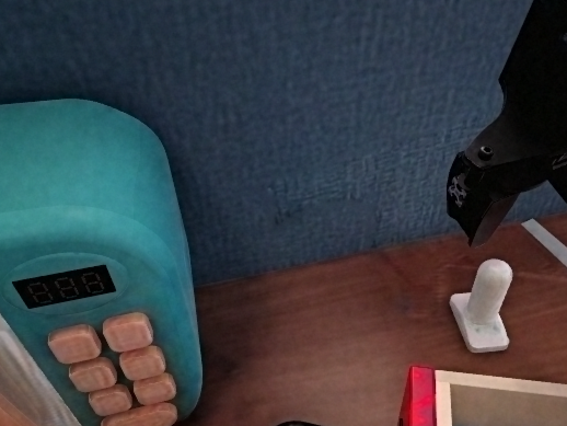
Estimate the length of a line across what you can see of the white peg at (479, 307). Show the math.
True span ≈ 5.7 cm
Endpoints: (477, 352), (482, 264)
Span in pixels = √((482 - 477)² + (352 - 264)²) = 88 px
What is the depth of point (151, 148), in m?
0.232
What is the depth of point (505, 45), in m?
0.285
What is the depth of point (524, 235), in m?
0.380
